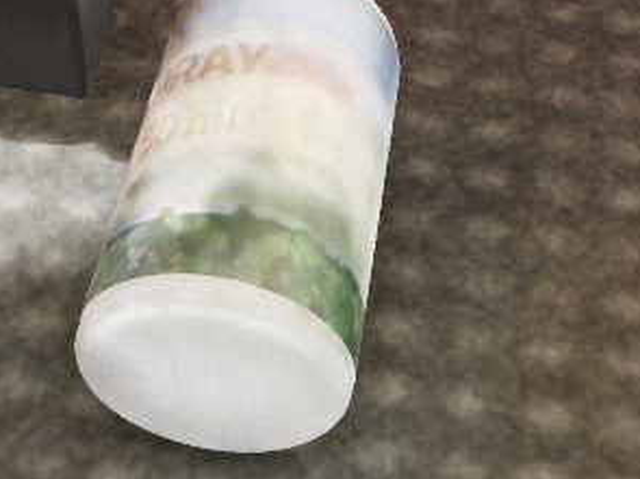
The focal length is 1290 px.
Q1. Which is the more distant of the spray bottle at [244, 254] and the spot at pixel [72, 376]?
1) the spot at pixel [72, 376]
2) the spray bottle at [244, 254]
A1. 1)

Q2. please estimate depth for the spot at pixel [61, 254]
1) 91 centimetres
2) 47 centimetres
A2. 2)

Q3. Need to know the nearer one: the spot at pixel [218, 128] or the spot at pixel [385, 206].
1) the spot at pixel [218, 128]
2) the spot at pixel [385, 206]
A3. 1)

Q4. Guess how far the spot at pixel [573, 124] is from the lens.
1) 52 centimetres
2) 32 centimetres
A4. 1)

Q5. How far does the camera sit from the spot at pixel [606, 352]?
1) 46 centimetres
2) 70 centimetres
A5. 1)

